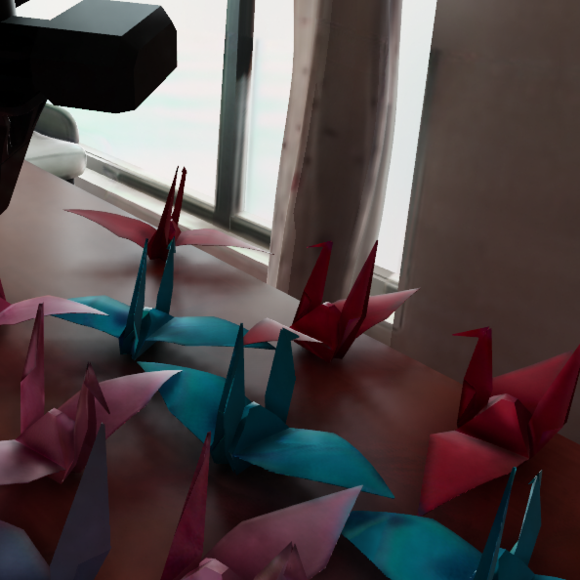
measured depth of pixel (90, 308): 371 millimeters
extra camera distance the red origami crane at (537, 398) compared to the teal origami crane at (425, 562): 84 millimeters
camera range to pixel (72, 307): 369 millimeters
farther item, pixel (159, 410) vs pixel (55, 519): pixel (159, 410)
